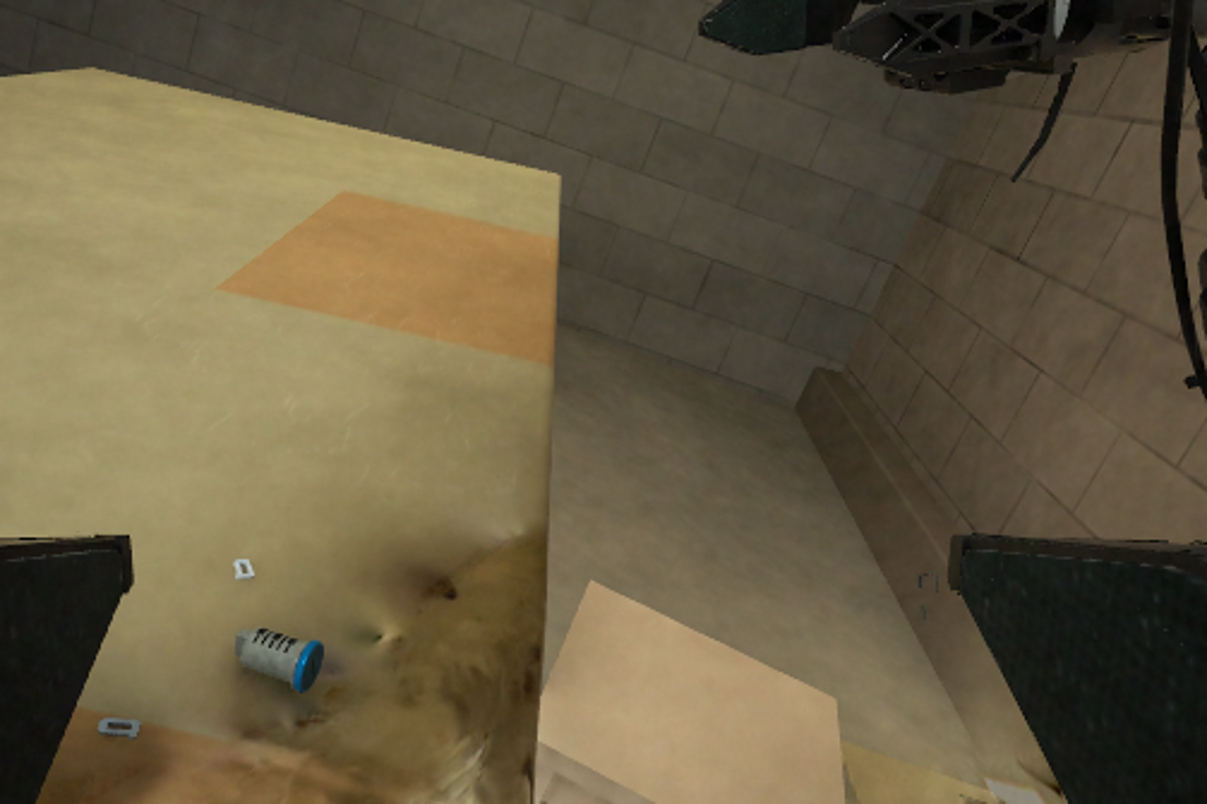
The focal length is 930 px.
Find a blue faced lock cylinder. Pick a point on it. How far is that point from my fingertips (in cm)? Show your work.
Where the fingertips would meet: pixel (540, 558), depth ≈ 9.4 cm
Blue faced lock cylinder: pixel (298, 663), depth ≈ 30.4 cm
Ahead = object depth - fingertip depth = 30.4 - 9.4 = 21.0 cm
Right of the fingertips ≈ -6.9 cm
Down from the fingertips ≈ 8.9 cm
Distance = √(ahead² + right² + down²) = √(21.0² + (-6.9)² + 8.9²) = 23.8 cm
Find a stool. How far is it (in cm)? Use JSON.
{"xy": [689, 721], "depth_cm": 88.7}
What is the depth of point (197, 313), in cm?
60.5
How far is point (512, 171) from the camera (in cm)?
139.0
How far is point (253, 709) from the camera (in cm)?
30.0
